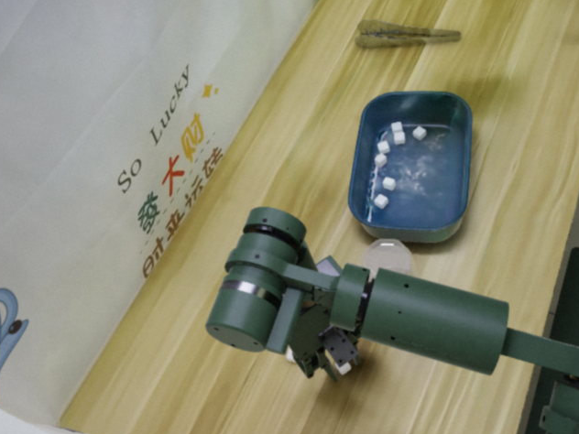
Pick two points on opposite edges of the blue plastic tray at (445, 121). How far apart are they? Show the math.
Real size: about 16.9 cm
Edge pixels: (352, 161), (469, 169)
Apparent size = sqrt((469 - 352)^2 + (169 - 161)^2) = 117 px
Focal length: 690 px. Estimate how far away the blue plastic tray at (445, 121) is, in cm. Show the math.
Distance = focal length * real size / apparent size = 690 * 16.9 / 117 = 99.7 cm
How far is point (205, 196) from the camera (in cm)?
114.5
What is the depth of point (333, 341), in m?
0.784
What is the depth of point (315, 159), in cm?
112.9
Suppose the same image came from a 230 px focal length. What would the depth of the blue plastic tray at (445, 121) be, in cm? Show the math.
Distance = focal length * real size / apparent size = 230 * 16.9 / 117 = 33.2 cm
